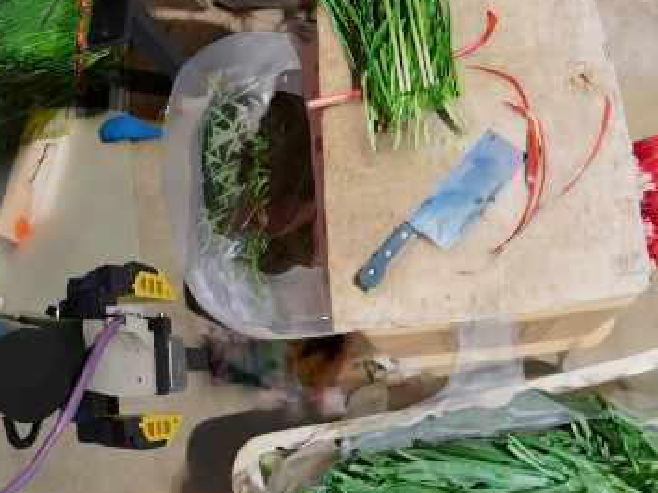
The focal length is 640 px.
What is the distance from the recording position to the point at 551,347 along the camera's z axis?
3.622 ft

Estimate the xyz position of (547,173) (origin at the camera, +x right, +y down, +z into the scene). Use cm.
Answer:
(28.9, -9.5, 80.1)

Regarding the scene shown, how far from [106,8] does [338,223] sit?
56.5 cm

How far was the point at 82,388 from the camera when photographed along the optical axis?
0.34m

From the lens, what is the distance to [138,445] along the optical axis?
460 mm

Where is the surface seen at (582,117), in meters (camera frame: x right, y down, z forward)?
(0.345, -0.173, 0.804)

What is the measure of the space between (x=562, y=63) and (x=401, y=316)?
0.42 m

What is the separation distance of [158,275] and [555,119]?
571 mm

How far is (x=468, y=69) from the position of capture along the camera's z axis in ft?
2.81

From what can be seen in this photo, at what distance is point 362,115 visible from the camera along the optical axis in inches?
34.69

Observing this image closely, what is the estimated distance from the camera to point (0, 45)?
146.0cm

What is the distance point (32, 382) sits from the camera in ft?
1.12

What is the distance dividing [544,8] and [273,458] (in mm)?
751

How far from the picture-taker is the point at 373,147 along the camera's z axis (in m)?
0.83
